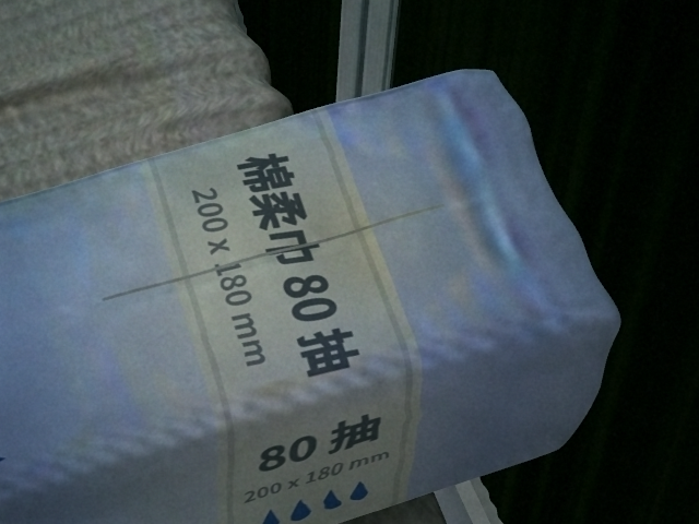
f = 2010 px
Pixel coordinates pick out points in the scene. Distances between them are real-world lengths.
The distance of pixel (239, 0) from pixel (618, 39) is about 896 mm.
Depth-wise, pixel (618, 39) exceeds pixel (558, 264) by 380 mm.
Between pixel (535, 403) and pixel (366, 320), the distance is 69 mm.
